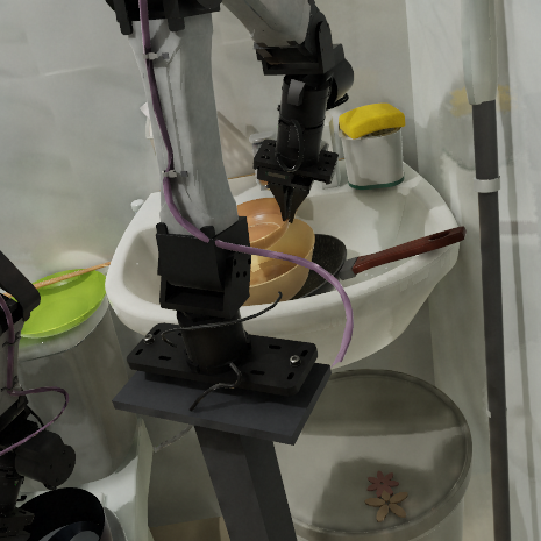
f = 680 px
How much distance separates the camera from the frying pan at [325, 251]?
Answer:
Depth: 107.1 cm.
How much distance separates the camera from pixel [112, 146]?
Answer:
Depth: 117.4 cm.
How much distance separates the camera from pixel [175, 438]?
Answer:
Depth: 131.7 cm.
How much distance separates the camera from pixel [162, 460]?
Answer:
Depth: 156.9 cm.
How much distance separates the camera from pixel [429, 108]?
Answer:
Depth: 102.0 cm.
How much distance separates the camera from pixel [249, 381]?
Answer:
Depth: 67.3 cm.
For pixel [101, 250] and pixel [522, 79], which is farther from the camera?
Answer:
Pixel [101, 250].
